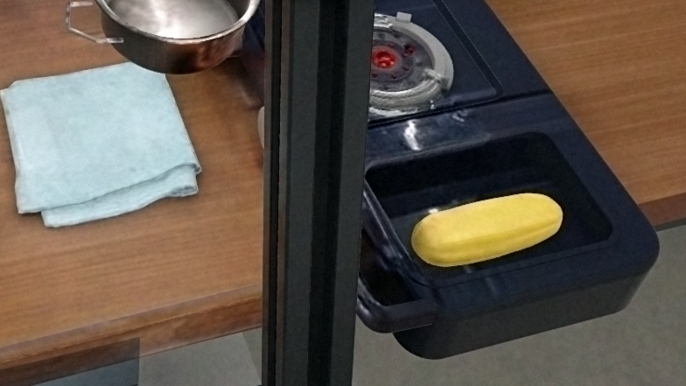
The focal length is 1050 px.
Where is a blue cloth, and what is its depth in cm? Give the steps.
Location: (131, 153)
Opposite edges: (13, 157), (185, 129)
Apparent size = sqrt((185 - 13)**2 + (157 - 129)**2) = 174 px
True size ~ 10.3 cm
Depth = focal length * true size / apparent size = 1050 * 10.3 / 174 = 62.2 cm
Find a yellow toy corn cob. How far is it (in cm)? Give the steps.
Location: (519, 217)
Opposite edges: (480, 201), (494, 258)
Apparent size = sqrt((494 - 480)**2 + (258 - 201)**2) = 59 px
True size ~ 3.1 cm
Depth = focal length * true size / apparent size = 1050 * 3.1 / 59 = 55.2 cm
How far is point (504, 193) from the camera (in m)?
0.605
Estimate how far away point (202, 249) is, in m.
0.579
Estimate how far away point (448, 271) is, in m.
0.562
